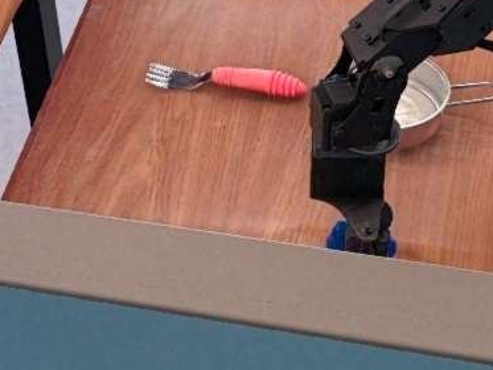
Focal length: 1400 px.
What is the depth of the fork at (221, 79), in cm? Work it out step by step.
Actual size ≈ 13.2 cm
Endpoints: (146, 74), (303, 85)
Size in the image = √((303 - 146)² + (85 - 74)²) = 157 px
Distance = focal length · actual size / size in the image = 1400 · 13.2 / 157 = 117.7 cm
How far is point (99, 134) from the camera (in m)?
1.134
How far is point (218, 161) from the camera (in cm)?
110.2
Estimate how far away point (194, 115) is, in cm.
114.3
